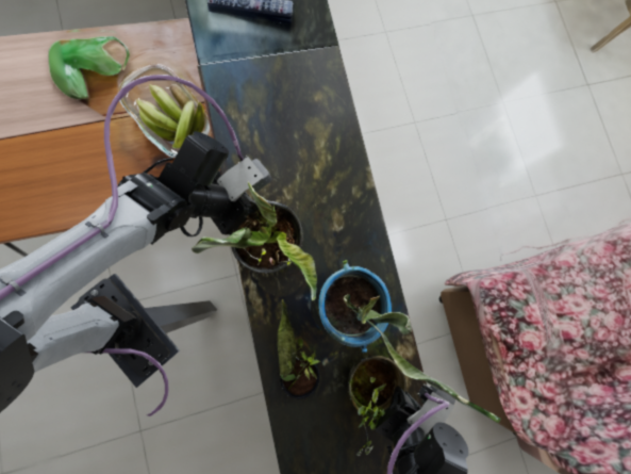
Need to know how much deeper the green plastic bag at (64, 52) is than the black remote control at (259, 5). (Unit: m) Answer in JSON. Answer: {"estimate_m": 0.167}
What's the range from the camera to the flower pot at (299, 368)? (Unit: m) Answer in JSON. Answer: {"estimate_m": 0.737}
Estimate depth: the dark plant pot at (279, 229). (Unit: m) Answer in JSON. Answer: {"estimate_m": 0.723}
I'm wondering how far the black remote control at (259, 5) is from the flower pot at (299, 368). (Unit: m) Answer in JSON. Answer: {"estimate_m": 0.828}
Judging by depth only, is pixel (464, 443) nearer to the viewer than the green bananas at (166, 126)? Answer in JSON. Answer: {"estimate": true}
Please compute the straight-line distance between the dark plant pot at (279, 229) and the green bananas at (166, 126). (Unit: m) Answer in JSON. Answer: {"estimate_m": 0.513}
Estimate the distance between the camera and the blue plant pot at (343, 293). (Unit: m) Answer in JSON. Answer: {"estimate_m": 0.726}
